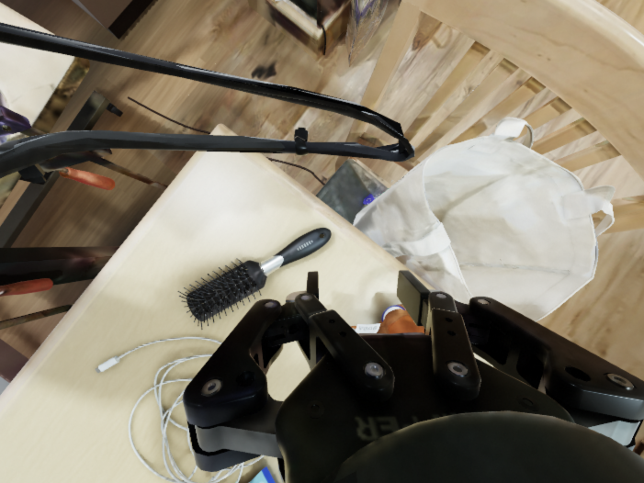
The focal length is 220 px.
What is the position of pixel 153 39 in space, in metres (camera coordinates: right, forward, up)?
(-0.825, 1.079, 0.986)

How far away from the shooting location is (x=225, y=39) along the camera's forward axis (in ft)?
3.58

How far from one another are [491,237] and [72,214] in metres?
1.68

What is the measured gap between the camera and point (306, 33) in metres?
1.00

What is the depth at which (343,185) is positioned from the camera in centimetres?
64.1

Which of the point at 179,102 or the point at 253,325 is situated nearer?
the point at 253,325

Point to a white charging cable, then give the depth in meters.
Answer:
[104, 366], 0.312 meters

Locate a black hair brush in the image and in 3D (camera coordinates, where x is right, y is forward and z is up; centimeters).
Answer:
[220, 294], at (-14.2, 31.1, -7.5)

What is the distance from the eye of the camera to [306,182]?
3.601 ft

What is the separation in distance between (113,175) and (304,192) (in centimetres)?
125.2

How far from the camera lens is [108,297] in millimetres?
320

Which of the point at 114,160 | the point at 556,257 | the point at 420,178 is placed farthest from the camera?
the point at 114,160

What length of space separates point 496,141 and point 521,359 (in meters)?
0.35

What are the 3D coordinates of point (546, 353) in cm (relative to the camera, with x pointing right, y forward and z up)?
(8.3, 8.3, -4.1)

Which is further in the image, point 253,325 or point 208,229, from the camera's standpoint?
point 208,229

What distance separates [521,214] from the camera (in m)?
0.41

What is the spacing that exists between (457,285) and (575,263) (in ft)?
0.64

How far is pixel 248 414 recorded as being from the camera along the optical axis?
6.7cm

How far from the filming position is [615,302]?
114.5 cm
